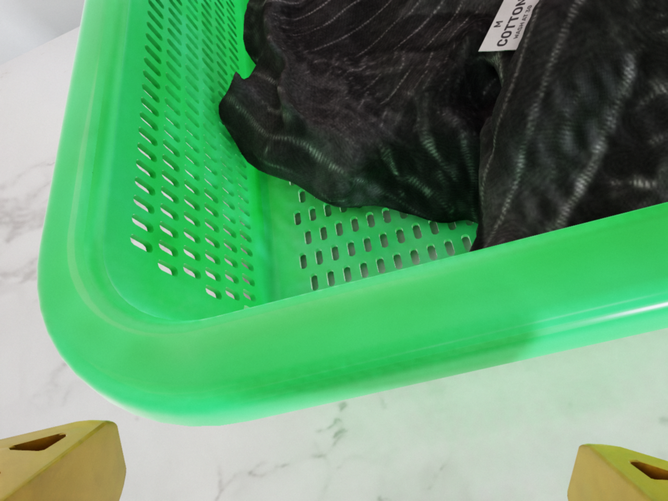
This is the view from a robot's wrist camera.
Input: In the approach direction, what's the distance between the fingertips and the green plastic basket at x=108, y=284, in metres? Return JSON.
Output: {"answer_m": 0.050}
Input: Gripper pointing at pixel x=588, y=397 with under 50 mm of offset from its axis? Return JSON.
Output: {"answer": false}
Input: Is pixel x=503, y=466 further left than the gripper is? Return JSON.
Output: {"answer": false}
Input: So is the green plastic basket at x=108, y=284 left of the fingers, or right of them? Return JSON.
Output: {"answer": "left"}
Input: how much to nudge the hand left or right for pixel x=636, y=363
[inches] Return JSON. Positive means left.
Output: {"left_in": -3.9}
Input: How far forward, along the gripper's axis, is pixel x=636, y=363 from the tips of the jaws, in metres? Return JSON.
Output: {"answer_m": 0.091}
